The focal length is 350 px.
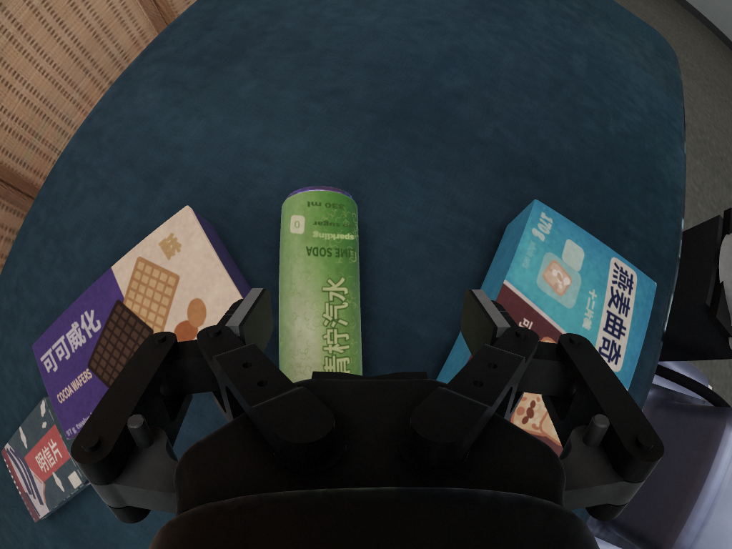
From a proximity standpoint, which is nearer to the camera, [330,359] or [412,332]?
[330,359]

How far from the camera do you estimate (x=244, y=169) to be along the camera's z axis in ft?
0.960

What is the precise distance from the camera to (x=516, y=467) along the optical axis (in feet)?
0.189

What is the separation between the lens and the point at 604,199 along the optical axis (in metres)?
0.287

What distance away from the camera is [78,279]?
0.272 meters

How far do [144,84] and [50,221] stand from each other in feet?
0.653

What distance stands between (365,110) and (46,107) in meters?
0.688

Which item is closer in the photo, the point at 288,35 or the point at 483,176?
the point at 483,176

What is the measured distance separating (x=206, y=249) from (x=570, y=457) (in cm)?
23.6

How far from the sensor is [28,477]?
204 millimetres

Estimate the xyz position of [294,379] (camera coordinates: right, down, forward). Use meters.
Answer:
(-0.044, 0.064, 0.205)

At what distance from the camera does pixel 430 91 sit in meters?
0.310

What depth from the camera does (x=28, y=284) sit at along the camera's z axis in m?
0.271

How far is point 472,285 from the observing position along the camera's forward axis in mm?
270

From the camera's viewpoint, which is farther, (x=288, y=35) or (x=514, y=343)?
(x=288, y=35)

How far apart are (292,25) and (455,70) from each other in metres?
0.200

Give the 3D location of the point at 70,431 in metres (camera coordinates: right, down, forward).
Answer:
(-0.247, 0.131, 0.197)
